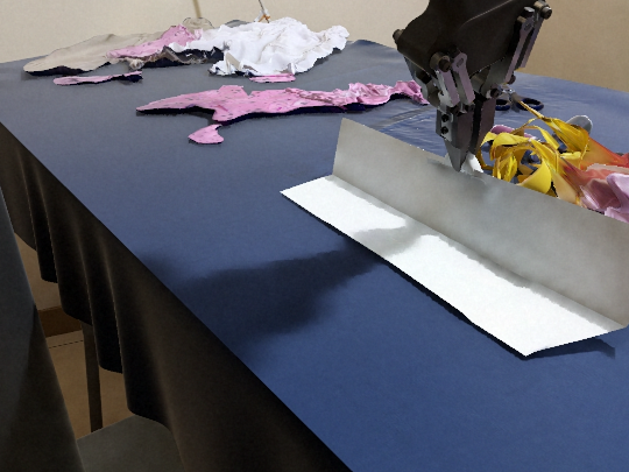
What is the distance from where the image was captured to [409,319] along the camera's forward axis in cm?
42.1

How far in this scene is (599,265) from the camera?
1.272ft

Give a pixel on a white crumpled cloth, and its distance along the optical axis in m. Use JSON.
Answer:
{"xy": [253, 49], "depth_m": 1.121}

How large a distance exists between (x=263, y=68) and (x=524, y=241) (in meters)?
0.68

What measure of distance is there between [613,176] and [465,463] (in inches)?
10.17

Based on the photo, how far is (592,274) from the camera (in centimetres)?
39.2

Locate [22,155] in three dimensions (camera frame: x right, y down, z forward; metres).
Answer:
(-0.336, -0.093, 0.827)

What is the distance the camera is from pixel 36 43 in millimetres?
1608

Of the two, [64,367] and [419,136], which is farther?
[64,367]

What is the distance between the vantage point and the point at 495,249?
0.46 metres

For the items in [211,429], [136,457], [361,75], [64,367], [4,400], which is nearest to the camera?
[211,429]

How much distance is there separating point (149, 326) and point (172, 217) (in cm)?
9.4

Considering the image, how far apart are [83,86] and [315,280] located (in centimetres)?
72.9

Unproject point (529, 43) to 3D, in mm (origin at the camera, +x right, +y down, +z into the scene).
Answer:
(128, -114, 425)

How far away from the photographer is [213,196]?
62.5cm

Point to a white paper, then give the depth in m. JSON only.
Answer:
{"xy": [535, 283], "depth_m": 0.426}

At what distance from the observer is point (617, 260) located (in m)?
0.38

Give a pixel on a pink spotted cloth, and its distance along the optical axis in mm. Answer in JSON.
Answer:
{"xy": [244, 105], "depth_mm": 846}

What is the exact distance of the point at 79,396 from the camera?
1.64 meters

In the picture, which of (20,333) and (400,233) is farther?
(20,333)
